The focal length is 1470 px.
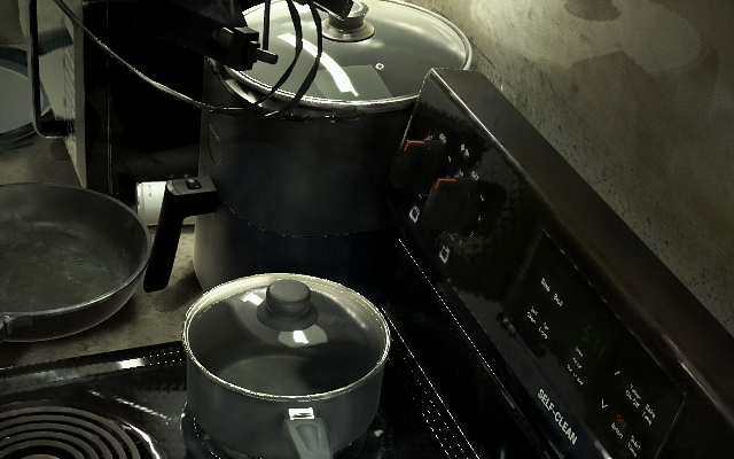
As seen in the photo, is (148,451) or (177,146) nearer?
(148,451)

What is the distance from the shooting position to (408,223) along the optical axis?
4.685ft

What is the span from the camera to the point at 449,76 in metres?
1.413

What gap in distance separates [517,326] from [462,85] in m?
0.270

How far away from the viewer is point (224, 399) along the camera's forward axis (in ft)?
4.278

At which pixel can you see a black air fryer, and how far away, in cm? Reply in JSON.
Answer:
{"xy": [220, 261], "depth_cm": 157.3}

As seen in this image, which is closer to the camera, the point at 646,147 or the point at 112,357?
the point at 646,147

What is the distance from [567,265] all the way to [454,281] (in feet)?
0.559

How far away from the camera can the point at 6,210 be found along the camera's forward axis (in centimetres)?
172.2

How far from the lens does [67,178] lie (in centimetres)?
186.0

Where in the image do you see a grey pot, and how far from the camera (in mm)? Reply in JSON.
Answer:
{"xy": [303, 421], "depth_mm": 1268}

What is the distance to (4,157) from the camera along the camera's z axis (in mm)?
1892

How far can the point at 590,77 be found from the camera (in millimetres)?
1348

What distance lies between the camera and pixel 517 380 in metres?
1.244

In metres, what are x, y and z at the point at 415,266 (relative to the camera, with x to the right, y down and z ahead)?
(0.049, 0.037, 1.478)

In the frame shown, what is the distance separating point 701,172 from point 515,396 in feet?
0.872

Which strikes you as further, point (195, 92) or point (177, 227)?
point (195, 92)

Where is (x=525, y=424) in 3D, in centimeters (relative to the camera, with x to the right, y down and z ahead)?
(13.8, 16.9, 128.0)

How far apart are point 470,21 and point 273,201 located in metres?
0.302
